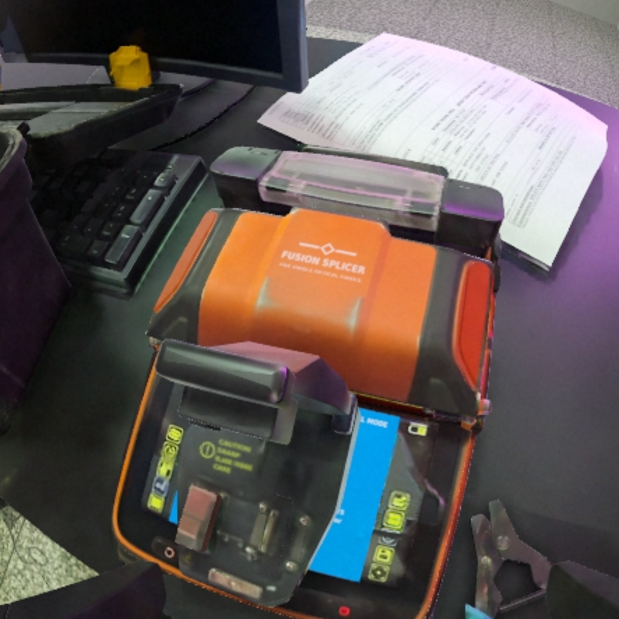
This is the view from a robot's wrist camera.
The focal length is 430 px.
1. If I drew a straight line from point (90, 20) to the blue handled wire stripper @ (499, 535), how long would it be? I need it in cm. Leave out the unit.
54.8
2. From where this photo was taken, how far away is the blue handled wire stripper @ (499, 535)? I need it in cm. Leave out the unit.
19.7
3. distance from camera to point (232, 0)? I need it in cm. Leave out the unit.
27.3
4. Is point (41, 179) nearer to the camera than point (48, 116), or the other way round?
point (48, 116)
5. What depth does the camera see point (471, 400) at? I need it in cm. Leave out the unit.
13.9
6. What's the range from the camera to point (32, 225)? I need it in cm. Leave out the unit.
24.6
